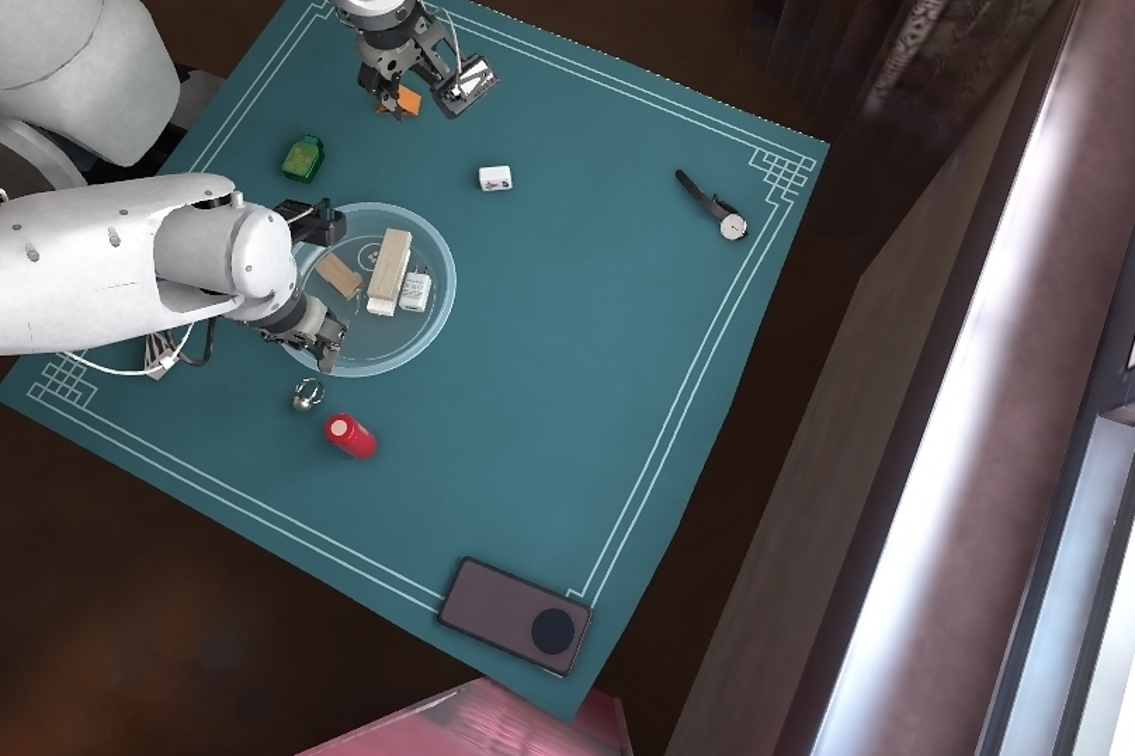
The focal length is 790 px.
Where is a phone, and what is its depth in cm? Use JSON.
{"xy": [538, 633], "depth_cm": 86.0}
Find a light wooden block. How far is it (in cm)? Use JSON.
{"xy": [389, 271], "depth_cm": 97.2}
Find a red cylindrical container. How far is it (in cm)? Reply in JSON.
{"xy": [347, 426], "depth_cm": 85.3}
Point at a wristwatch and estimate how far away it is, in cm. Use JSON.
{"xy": [733, 219], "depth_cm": 101.2}
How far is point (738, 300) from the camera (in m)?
0.993
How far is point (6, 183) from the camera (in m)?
1.120
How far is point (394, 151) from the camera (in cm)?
106.7
